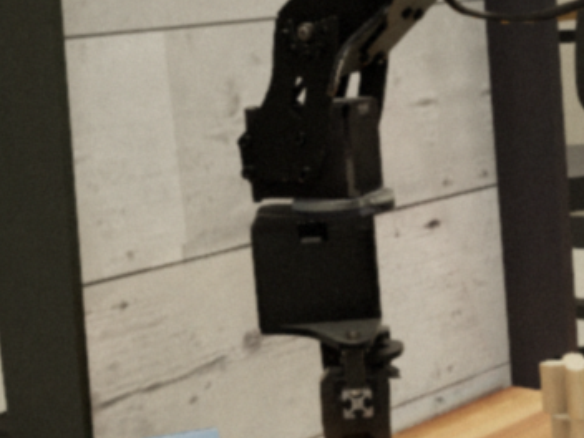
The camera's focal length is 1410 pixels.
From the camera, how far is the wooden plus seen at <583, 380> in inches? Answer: 25.7 in
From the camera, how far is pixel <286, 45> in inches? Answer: 20.3 in
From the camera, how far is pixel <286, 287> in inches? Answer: 20.9 in
